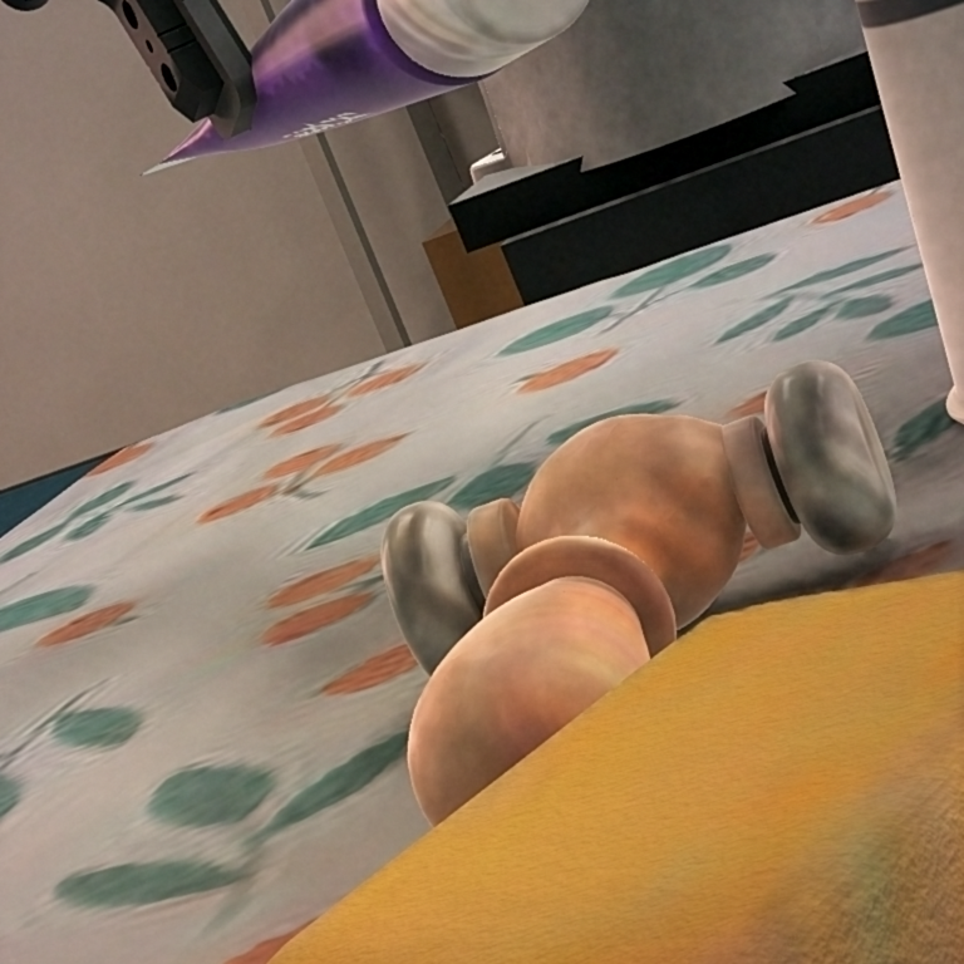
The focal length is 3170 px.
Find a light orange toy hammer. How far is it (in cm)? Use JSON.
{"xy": [604, 525], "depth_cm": 47.0}
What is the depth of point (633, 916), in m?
0.291
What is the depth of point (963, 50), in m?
0.515
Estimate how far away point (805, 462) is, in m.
0.469
